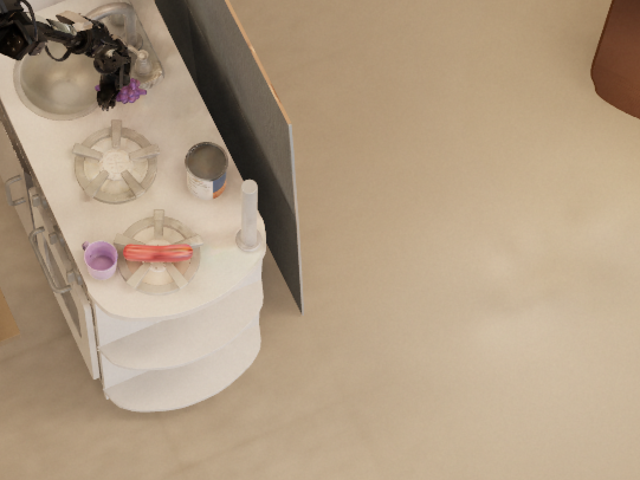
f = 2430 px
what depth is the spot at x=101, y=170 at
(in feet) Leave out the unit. 13
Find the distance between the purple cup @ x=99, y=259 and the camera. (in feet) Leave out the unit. 12
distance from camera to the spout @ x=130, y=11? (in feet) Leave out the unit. 12
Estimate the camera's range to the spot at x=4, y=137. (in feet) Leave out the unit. 13
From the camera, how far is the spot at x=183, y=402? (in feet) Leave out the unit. 14
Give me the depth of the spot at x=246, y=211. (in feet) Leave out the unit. 12
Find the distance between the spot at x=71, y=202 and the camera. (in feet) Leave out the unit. 13
